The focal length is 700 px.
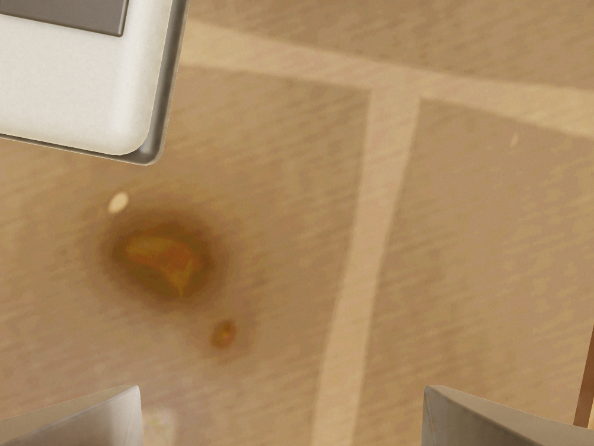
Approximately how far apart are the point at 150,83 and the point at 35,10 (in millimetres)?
154

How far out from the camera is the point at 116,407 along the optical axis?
0.094 metres

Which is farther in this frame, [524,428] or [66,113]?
[66,113]

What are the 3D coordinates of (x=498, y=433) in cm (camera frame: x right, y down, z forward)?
(2.1, 2.2, 7.2)

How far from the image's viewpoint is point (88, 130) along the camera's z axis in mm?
834

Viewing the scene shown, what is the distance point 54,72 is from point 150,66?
0.112m

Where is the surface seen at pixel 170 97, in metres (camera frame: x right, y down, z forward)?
(-0.172, -0.170, 0.943)

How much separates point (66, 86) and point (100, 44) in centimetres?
6.5

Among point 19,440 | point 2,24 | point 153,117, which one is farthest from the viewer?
point 153,117

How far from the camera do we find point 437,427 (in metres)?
0.098

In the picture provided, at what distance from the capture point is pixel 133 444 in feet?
0.341

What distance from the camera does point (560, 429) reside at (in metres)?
0.070

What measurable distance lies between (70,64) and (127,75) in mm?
68

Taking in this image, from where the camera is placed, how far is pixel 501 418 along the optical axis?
76 mm

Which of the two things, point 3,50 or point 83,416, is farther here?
point 3,50

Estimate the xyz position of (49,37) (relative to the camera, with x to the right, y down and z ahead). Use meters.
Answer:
(-0.293, -0.220, 0.824)

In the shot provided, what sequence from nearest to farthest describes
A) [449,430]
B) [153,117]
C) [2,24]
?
[449,430] < [2,24] < [153,117]

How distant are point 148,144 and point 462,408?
34.29 inches

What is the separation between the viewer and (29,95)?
2.715 feet

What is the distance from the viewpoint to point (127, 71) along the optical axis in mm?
829

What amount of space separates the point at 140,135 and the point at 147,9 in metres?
0.149

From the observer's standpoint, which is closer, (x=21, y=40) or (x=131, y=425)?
(x=131, y=425)

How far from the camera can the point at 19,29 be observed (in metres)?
0.823
